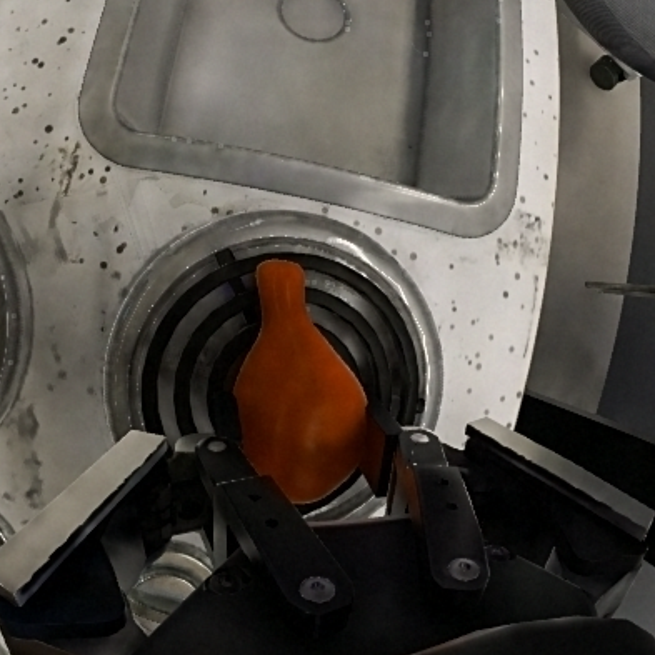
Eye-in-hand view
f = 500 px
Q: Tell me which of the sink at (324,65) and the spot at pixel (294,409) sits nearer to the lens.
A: The closer one is the spot at pixel (294,409).
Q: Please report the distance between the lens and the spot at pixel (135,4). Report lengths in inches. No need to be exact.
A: 6 inches or so.
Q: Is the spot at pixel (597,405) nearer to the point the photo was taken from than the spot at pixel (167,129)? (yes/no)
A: No.
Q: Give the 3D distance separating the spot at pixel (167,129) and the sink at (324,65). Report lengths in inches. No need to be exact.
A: They're about 4 inches apart.
